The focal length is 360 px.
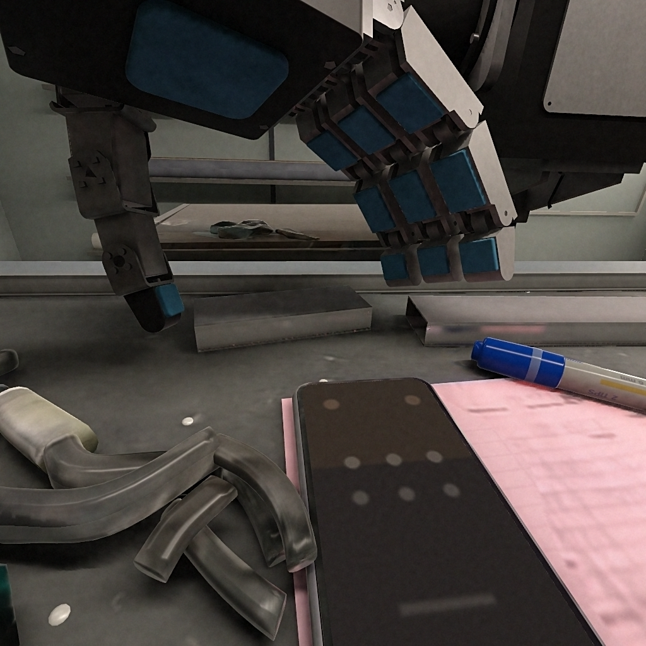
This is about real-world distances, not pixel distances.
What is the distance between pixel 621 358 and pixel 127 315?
0.363 metres

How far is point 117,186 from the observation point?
7.14 inches

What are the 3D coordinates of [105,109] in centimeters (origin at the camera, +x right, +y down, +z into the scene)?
(-10.8, -10.6, 17.7)

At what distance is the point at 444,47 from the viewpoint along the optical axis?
44.4cm

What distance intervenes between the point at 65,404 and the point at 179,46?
174 millimetres

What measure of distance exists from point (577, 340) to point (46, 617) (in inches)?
12.29

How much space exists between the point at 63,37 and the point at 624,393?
29.7 centimetres

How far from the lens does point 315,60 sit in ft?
0.475

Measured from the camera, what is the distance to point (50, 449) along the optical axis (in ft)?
0.427

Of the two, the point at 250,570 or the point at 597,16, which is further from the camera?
the point at 597,16

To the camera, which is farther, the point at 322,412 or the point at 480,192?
the point at 480,192

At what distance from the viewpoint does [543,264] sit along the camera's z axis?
37.5cm

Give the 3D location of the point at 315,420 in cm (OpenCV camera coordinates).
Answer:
(-0.4, 4.4, 16.0)

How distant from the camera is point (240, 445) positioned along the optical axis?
0.423 ft

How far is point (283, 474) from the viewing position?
4.67 inches

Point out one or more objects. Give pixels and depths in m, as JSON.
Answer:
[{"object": "small grey offcut", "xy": [257, 326], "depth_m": 0.239}, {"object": "marker", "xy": [586, 374], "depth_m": 0.194}, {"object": "grey strip", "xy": [549, 313], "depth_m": 0.260}]

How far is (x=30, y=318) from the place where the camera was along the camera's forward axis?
0.272 metres

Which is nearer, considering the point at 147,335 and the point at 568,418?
the point at 568,418
